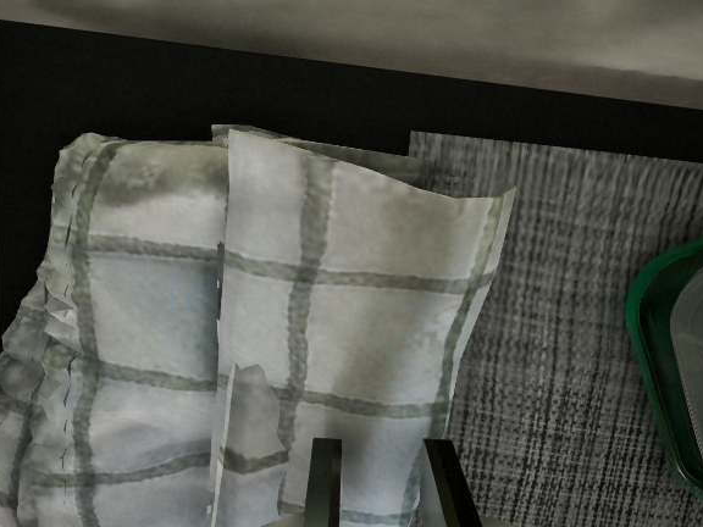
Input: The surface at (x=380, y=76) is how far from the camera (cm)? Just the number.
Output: 15.3
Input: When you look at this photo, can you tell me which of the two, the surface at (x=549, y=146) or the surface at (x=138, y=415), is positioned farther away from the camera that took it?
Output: surface at (x=549, y=146)
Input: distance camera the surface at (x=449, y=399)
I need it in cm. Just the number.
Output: 12.7
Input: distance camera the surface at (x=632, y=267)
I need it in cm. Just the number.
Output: 16.3
